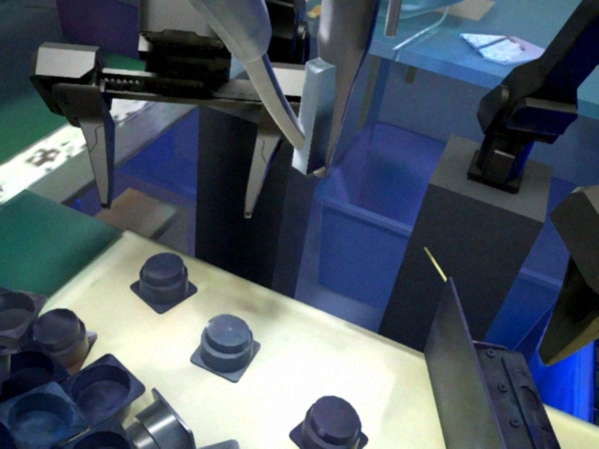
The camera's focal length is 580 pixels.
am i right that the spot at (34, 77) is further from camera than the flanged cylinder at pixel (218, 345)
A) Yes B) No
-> B
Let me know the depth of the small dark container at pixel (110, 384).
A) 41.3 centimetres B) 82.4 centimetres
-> A
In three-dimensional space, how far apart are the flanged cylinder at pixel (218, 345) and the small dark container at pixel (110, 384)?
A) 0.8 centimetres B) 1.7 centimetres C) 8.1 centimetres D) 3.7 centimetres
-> C
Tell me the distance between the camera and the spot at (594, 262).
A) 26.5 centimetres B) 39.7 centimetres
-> A
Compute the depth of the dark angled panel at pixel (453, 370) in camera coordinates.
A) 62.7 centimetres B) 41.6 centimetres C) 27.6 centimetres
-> B
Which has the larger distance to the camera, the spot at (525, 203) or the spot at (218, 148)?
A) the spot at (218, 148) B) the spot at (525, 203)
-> A
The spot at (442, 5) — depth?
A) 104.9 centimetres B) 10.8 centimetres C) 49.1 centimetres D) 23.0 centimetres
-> A
